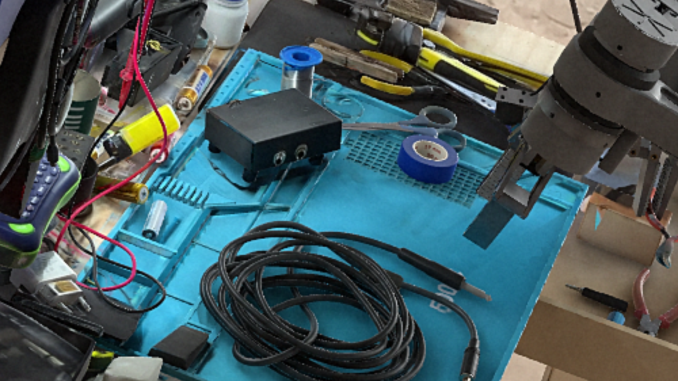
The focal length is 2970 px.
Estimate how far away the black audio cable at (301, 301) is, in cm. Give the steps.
Physical size ≈ 19.2 cm
Edge pixels: (204, 272), (422, 337)
Size in the image = sqrt((422 - 204)^2 + (337 - 272)^2) = 227 px
Depth = focal length * physical size / size in the image = 2970 * 19.2 / 227 = 251.2 cm
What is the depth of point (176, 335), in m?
2.403
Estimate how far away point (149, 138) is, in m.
2.614
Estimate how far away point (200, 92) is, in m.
2.716
